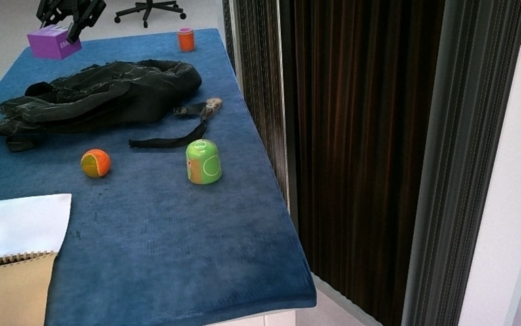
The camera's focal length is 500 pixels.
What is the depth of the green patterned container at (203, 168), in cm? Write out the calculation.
Actual span ~ 5.4 cm
Edge pixels: (187, 171), (220, 166)
Apparent span = sqrt((220 - 187)**2 + (171 - 166)**2) = 33 px
Depth = focal length * actual span / apparent span = 500 * 5.4 / 33 = 81.8 cm
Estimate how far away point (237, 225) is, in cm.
70.9
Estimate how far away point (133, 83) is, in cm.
93.8
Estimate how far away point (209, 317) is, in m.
0.577
